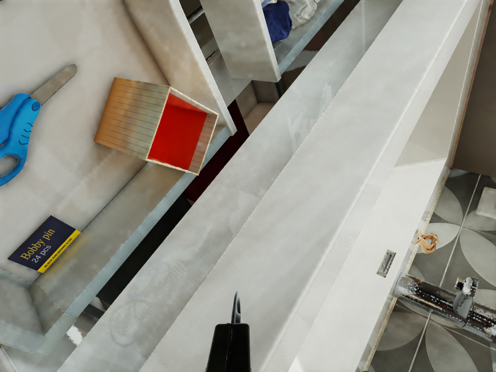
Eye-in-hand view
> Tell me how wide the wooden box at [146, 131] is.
6.9 centimeters.
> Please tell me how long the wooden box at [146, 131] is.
11.2 centimeters.
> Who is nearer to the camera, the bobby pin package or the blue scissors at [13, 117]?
The blue scissors.
